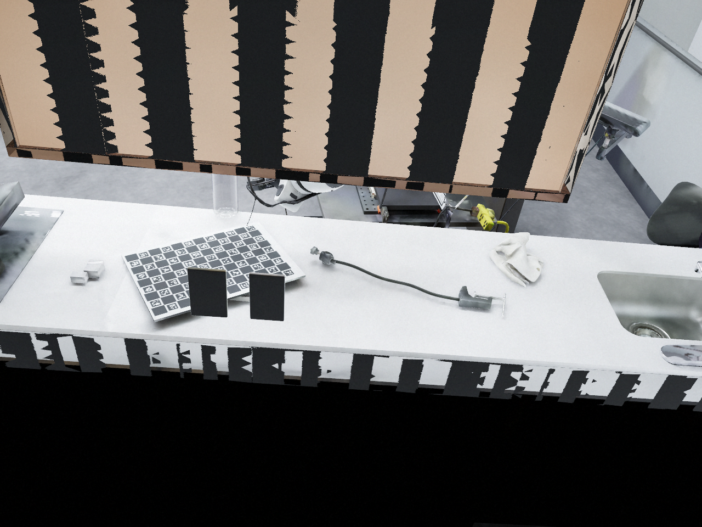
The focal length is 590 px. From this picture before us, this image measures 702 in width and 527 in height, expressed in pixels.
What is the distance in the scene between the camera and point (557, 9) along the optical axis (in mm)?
793

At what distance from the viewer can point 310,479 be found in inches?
59.83

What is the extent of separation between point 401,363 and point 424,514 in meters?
0.617

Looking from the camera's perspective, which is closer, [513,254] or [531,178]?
[531,178]

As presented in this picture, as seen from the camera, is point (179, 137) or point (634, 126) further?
point (634, 126)

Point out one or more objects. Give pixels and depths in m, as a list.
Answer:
- crumpled white cloth (522,265): 1.622 m
- black gooseneck clamp (328,258): 1.561 m
- faucet base plate (668,351): 1.432 m
- water bottle (227,200): 1.667 m
- small block (96,265): 1.463 m

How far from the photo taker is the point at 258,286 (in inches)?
43.04

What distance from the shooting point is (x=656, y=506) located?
6.252 ft

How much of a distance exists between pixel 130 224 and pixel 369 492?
0.979 metres

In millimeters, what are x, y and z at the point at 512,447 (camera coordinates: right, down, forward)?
(468, 532, 1708)

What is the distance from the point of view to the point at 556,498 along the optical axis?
1879 millimetres

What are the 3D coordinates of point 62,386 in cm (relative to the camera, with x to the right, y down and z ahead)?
(-63.5, 26.9, 129.6)

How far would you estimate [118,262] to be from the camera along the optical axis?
151.6 centimetres

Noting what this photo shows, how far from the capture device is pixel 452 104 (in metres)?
0.876

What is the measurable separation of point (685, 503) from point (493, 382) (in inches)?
43.46

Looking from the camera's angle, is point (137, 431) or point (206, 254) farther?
point (206, 254)

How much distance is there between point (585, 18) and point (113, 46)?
65.8cm

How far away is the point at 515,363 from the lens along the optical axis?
122.7 centimetres
